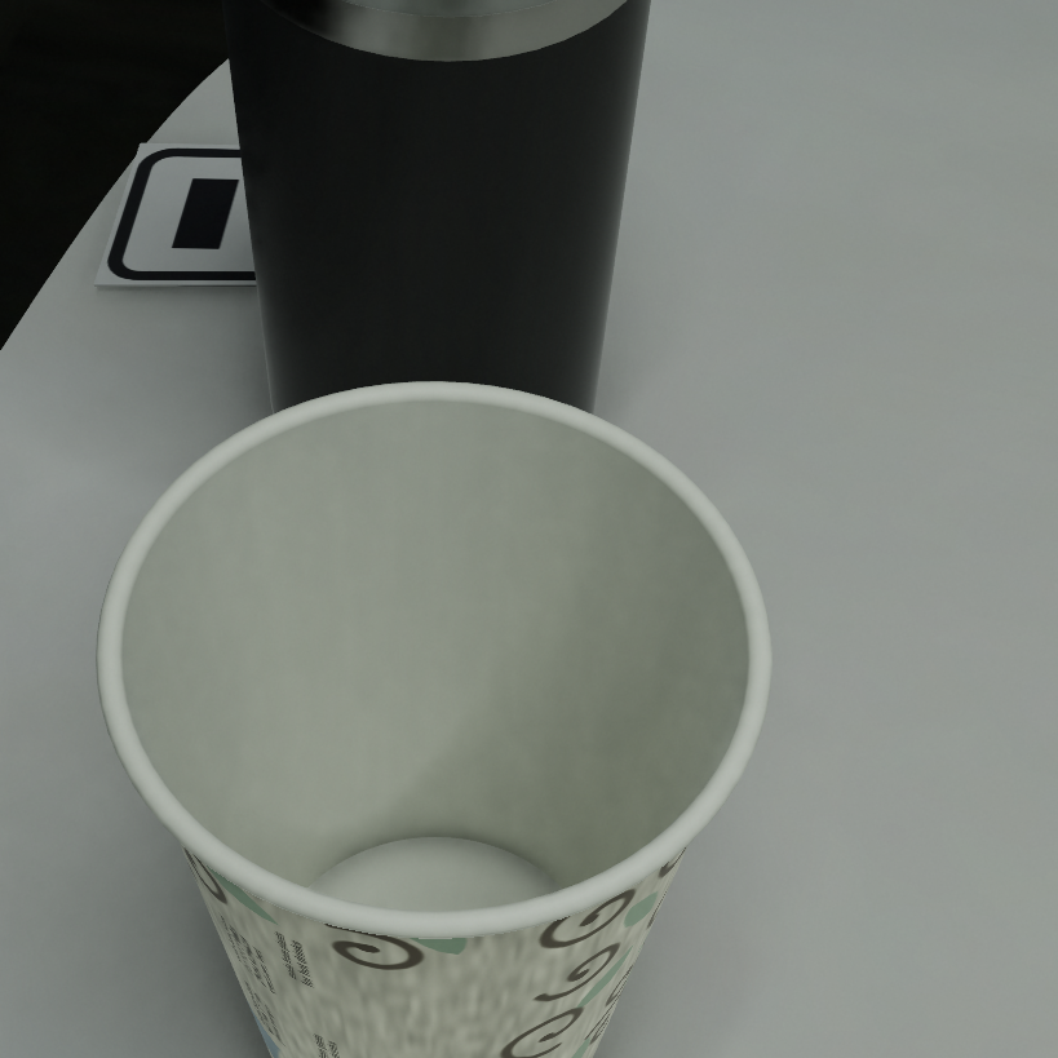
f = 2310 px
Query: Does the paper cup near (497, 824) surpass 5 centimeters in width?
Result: yes
